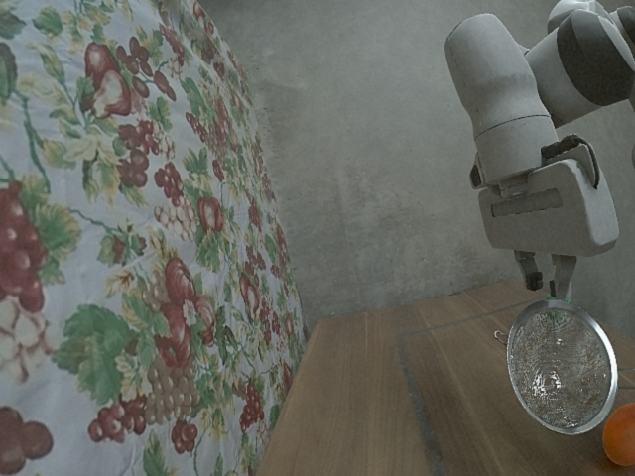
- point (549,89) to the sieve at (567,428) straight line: 0.319m
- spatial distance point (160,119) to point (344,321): 0.796m
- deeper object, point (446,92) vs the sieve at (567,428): Point (446,92)
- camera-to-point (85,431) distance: 0.137m
